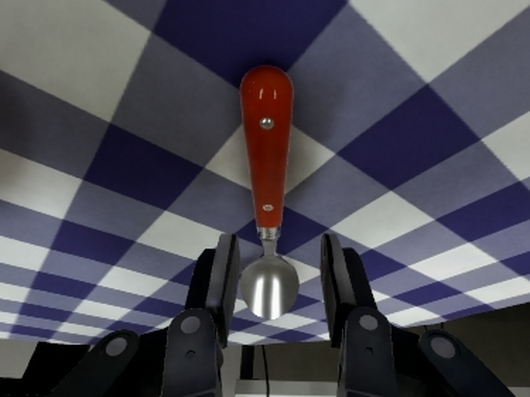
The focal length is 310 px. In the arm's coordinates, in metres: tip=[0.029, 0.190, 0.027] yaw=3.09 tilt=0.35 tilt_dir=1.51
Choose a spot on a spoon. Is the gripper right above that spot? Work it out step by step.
Spoon: at (281, 284)
Where the gripper would land: (279, 205)
Offset right in the picture ≈ 0.002 m
Offset up in the picture ≈ -0.099 m
Picture right, in the arm's axes = (cos(yaw), sin(yaw)) = (cos(3.09), sin(3.09)) = (-0.999, 0.052)
Picture up, in the arm's axes = (-sin(yaw), cos(yaw)) = (-0.052, -0.999)
Move = offset right × picture right + offset up × picture up = 0.002 × (-0.999, 0.052) + (-0.099) × (-0.052, -0.999) = (0.003, 0.099) m
Target = tip + move = (0.029, 0.190) + (0.003, 0.099) = (0.032, 0.289) m
Length of the move = √(0.003² + 0.099²) = 0.099 m
Lined up (within 0.02 m)? 0.099 ≥ 0.02, so no
